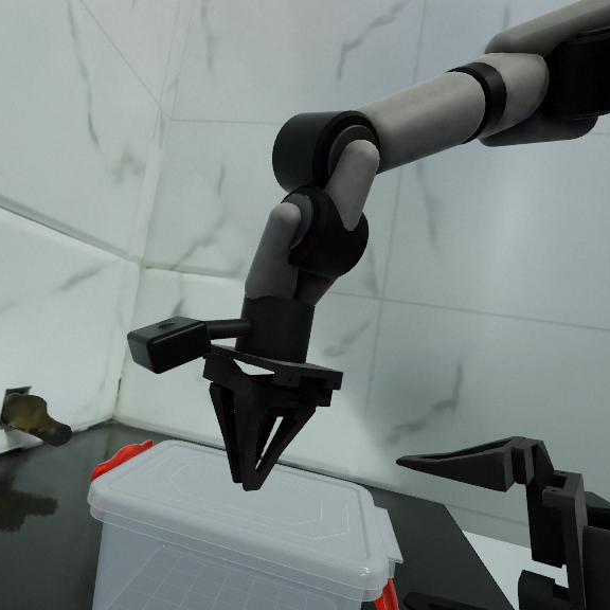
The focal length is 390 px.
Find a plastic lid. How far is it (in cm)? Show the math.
Position in the image: (290, 525)
Opposite edges: (120, 464), (399, 548)
Size in pixels = √((399 - 120)² + (548 - 464)²) = 291 px
Physical size ≈ 20.6 cm
Depth = focal length · physical size / size in pixels = 390 · 20.6 / 291 = 27.6 cm
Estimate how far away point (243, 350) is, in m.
0.29
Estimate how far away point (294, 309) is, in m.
0.28
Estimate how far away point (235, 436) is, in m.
0.30
